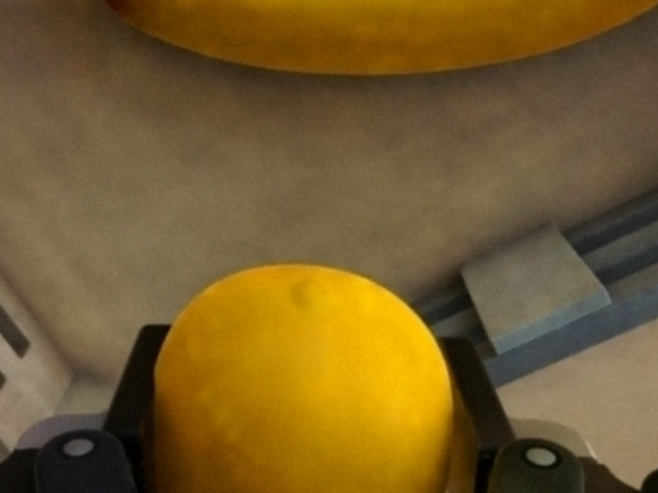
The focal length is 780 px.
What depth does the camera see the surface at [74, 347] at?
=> 25.3 centimetres
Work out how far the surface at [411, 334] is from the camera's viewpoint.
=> 12.5 centimetres
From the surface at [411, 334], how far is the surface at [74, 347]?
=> 16.2 centimetres
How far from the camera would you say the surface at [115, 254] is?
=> 24.1 centimetres
